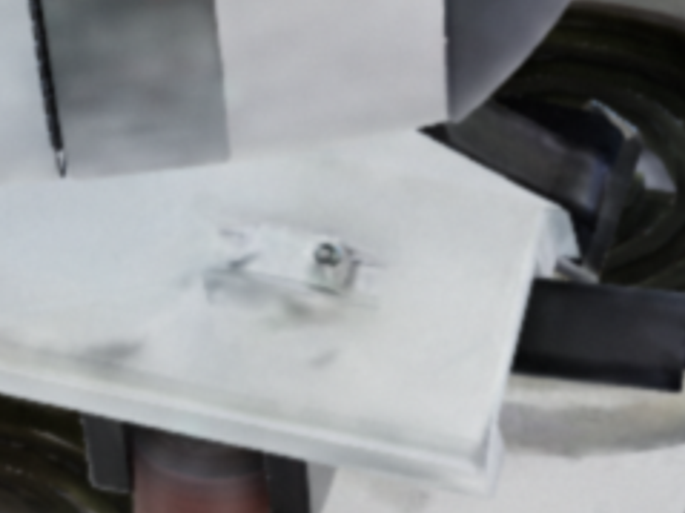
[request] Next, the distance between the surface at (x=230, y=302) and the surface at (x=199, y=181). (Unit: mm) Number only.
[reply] 17
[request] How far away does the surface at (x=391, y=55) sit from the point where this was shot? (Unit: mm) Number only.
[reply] 610
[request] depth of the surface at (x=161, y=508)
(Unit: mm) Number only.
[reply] 901
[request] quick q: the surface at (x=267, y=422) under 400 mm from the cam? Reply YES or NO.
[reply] NO
